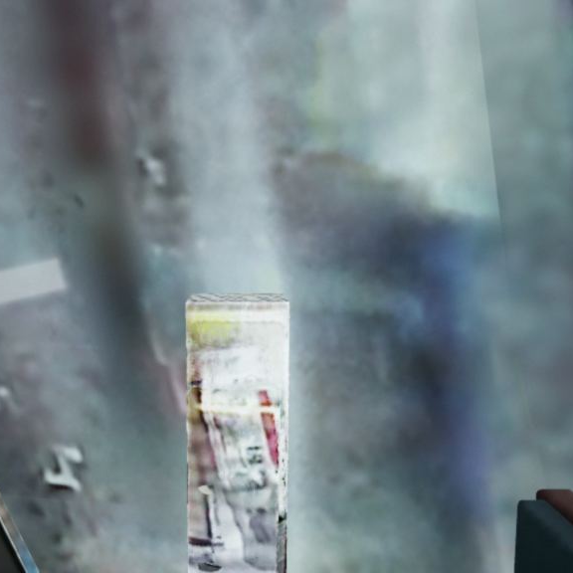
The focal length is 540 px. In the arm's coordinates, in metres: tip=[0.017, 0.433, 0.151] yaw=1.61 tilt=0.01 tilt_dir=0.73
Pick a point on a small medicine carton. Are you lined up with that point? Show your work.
Small medicine carton: pixel (247, 339)
Where the gripper would land: (228, 348)
Gap right in the image ≈ 0.007 m
Gap up in the image ≈ 0.004 m
Image right, in the arm's axes = (cos(yaw), sin(yaw)) = (cos(1.61), sin(1.61)) = (-0.039, 0.999)
Image up, in the arm's axes = (-sin(yaw), cos(yaw)) = (-0.999, -0.039)
Move = gap right × image right + gap up × image up = 0.007 × (-0.039, 0.999) + 0.004 × (-0.999, -0.039) = (-0.004, 0.007) m
Goal = tip + move = (0.017, 0.433) + (-0.004, 0.007) = (0.013, 0.440) m
Length of the move = √((-0.004)² + 0.007²) = 0.008 m
Lined up (within 0.02 m)? 0.008 < 0.02, so yes
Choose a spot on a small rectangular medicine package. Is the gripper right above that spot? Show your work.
Small rectangular medicine package: pixel (239, 504)
Where the gripper would land: (228, 348)
Gap right in the image ≈ 0.004 m
Gap up in the image ≈ -0.059 m
Image right, in the arm's axes = (cos(yaw), sin(yaw)) = (cos(1.61), sin(1.61)) = (-0.039, 0.999)
Image up, in the arm's axes = (-sin(yaw), cos(yaw)) = (-0.999, -0.039)
Move = gap right × image right + gap up × image up = 0.004 × (-0.039, 0.999) + (-0.059) × (-0.999, -0.039) = (0.059, 0.006) m
Goal = tip + move = (0.017, 0.433) + (0.059, 0.006) = (0.076, 0.439) m
Length of the move = √(0.059² + 0.006²) = 0.059 m
Lined up (within 0.02 m)? 0.059 ≥ 0.02, so no
